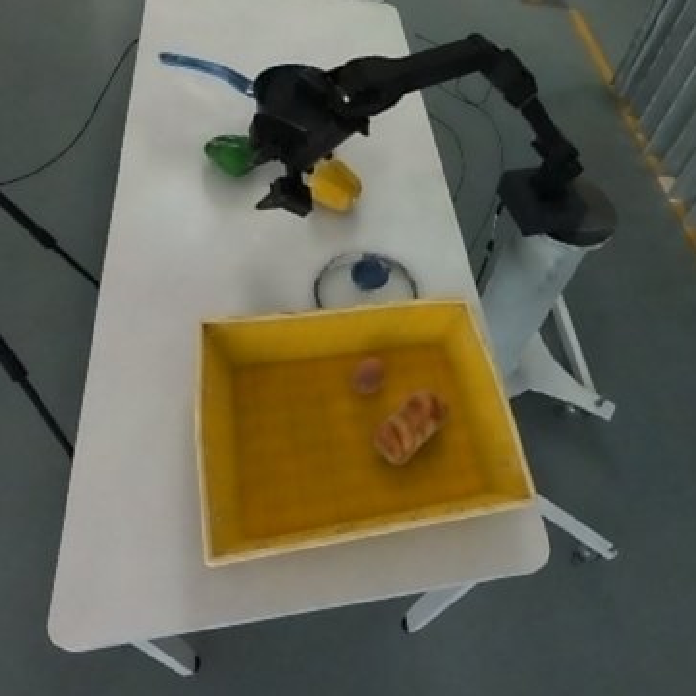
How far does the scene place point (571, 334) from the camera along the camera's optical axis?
1.889 meters

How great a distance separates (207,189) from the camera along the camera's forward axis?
1.079m

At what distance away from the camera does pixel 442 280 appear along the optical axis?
1.018 metres

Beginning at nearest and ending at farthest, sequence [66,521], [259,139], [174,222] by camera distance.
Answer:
[66,521] < [259,139] < [174,222]

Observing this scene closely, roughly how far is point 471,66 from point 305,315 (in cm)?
43.6

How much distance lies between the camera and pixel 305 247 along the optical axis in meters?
1.030

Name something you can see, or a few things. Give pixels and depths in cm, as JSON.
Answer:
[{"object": "yellow bell pepper", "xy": [330, 176], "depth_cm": 103.4}, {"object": "golden brown bread", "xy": [430, 403], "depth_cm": 82.7}, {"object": "yellow basket", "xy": [292, 409], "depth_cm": 85.9}]

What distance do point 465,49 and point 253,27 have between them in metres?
0.746

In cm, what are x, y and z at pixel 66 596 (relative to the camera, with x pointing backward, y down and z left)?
(-73.5, 27.5, 30.8)

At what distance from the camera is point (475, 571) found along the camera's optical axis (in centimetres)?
77.2

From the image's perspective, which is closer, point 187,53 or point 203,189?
point 203,189

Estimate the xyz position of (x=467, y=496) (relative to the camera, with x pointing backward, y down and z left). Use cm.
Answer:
(-81.0, 20.2, -16.5)

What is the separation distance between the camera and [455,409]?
0.877 metres

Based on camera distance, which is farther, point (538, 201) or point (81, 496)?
point (538, 201)

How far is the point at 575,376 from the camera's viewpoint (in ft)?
6.074

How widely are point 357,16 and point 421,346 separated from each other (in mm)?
980

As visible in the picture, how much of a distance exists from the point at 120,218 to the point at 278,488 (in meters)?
0.539

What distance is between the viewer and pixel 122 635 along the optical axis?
2.356ft
